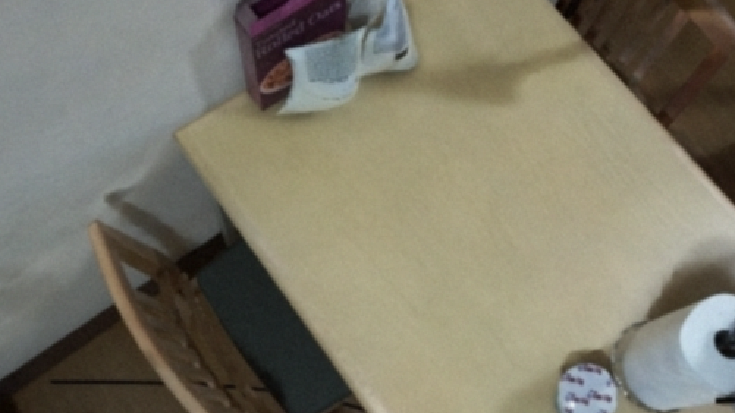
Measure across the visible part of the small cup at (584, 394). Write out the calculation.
Real size ~ 10.0 cm
Opposite edges: (554, 394), (617, 394)
Size in the image = 617 - 554 = 63 px
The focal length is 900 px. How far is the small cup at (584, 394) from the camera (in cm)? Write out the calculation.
Distance = focal length * real size / size in the image = 900 * 10.0 / 63 = 142.9 cm
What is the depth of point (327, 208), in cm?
158.1
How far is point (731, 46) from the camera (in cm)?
168.8
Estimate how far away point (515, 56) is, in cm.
173.0
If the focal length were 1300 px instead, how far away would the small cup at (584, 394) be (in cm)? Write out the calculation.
Distance = focal length * real size / size in the image = 1300 * 10.0 / 63 = 206.3 cm
